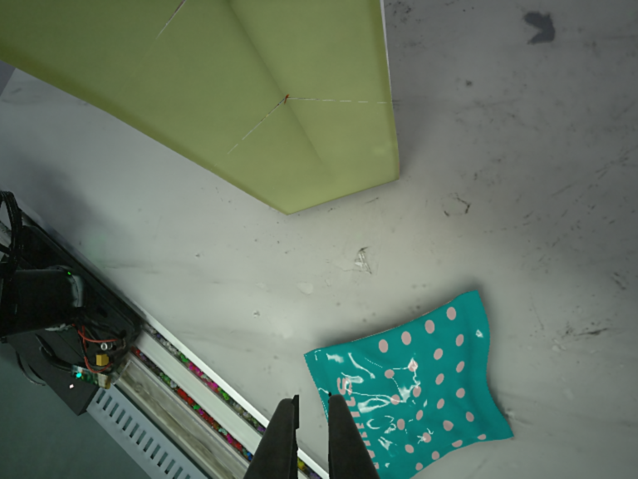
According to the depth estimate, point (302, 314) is 30.2cm from the camera.
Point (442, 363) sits 24.0cm from the camera.
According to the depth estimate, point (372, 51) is 11.2cm from the camera.
